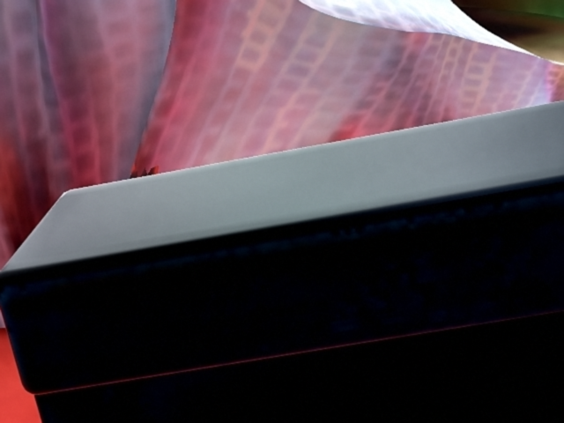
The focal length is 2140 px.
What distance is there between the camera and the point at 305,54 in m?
0.696

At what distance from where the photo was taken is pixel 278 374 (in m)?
0.535

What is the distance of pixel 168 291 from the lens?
0.526 meters

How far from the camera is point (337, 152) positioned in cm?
56.8

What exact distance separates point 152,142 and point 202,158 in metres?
0.019

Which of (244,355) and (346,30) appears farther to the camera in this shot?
(346,30)

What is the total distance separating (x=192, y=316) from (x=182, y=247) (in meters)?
0.018

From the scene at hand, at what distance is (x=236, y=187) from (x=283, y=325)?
0.050 m

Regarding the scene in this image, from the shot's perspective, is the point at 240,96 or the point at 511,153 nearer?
the point at 511,153

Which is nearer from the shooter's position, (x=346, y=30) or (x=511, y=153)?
(x=511, y=153)

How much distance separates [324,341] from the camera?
1.719ft

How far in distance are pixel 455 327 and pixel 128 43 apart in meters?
0.196

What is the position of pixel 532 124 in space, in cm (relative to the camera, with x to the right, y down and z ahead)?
(6.4, -2.2, 55.0)

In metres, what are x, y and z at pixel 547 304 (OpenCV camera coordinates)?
(0.063, 0.022, 0.512)

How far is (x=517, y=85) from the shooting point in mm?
760

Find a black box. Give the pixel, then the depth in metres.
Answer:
(425, 234), 0.511 metres

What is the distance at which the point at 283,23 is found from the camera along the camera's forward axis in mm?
686

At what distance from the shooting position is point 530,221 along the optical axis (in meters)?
0.505
